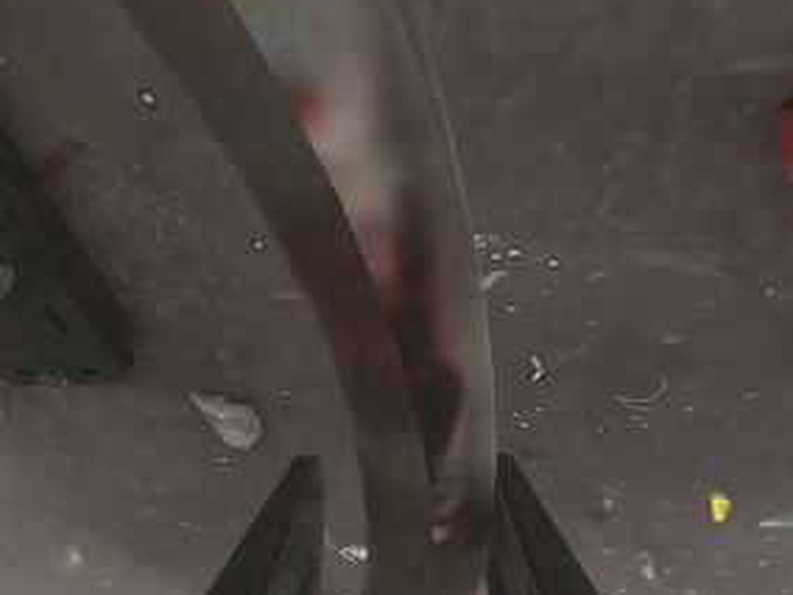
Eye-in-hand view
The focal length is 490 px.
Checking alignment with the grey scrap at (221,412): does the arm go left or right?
left
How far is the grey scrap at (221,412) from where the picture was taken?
283 millimetres
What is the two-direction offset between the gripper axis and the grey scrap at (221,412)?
left by 99 millimetres, down by 139 millimetres
